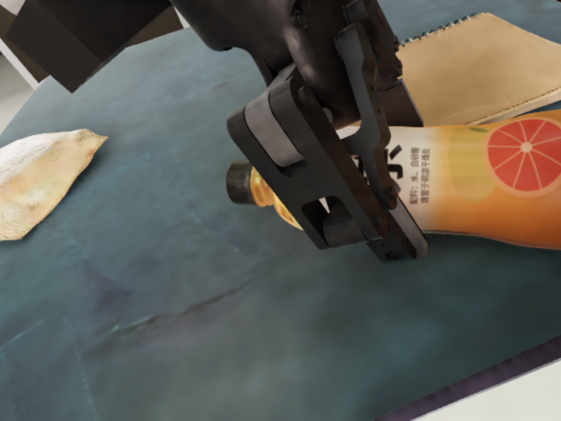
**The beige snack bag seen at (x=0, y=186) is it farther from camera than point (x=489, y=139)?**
Yes.

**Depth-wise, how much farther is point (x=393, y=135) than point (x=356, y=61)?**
About 5.3 cm.

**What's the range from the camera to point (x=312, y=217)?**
About 11.6 cm.

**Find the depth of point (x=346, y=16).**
About 13.6 cm.

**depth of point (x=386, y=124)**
About 12.6 cm.

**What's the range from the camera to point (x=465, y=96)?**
About 25.9 cm.

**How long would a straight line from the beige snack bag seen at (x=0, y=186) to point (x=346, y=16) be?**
About 32.3 cm.

